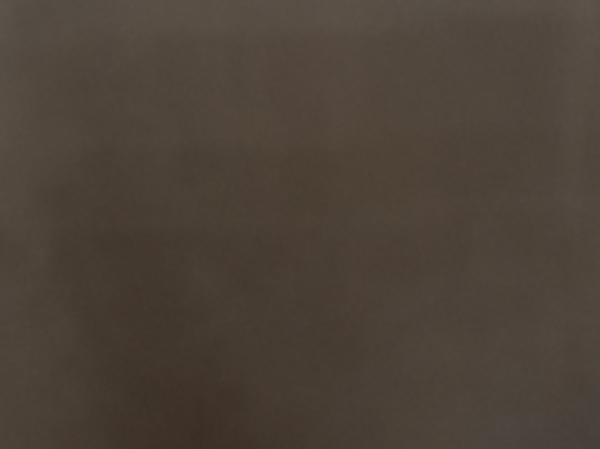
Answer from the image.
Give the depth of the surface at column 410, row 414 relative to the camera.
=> 10.0cm
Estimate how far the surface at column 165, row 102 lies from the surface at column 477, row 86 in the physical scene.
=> 1.4cm
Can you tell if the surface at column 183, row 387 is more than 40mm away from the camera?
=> Yes
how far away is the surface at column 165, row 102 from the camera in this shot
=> 9.1cm
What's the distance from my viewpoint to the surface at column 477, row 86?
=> 9.0cm
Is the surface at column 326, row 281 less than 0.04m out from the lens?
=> No
